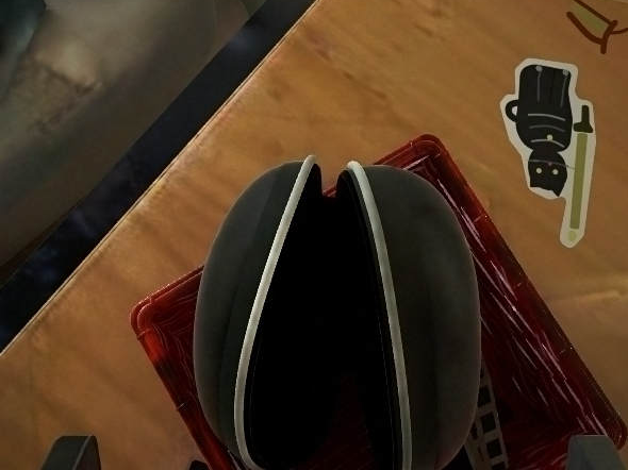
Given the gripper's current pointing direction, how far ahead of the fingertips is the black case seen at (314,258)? 83mm more.
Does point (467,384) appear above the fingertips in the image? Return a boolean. True.
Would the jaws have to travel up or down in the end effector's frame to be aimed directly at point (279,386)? Move down.
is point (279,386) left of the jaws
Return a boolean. true
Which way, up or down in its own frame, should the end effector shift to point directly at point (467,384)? It's down.
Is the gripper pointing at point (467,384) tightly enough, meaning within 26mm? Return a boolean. false
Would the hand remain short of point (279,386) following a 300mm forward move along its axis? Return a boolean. false
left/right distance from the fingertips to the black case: Just about 7mm to the left.
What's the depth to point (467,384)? Approximately 224mm.
